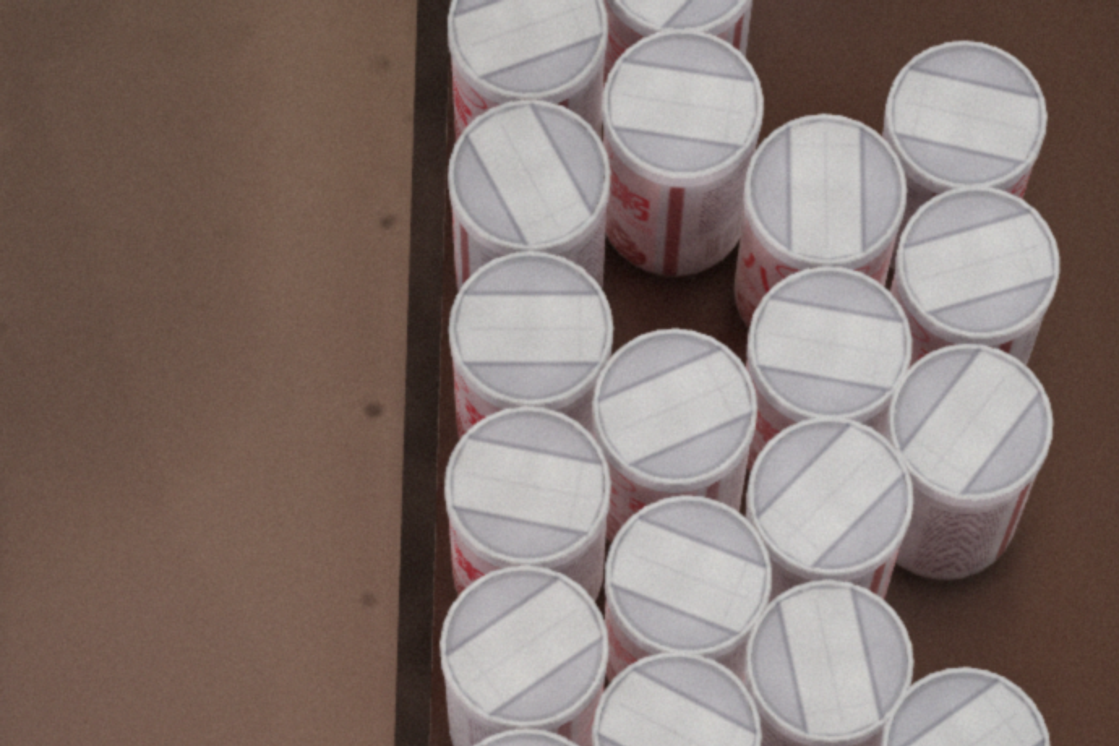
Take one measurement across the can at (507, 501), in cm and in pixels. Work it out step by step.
Real size ≈ 6.5 cm
Edges: (446, 498), (609, 506)
Size in pixels = sqrt((609 - 446)^2 + (506 - 498)^2) = 163 px
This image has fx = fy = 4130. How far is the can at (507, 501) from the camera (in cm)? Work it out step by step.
Depth = focal length * real size / size in pixels = 4130 * 6.5 / 163 = 164.7 cm
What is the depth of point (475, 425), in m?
1.640
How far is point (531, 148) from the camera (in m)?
1.678
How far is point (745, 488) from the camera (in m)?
1.761
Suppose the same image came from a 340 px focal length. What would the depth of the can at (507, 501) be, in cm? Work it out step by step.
Depth = focal length * real size / size in pixels = 340 * 6.5 / 163 = 13.6 cm
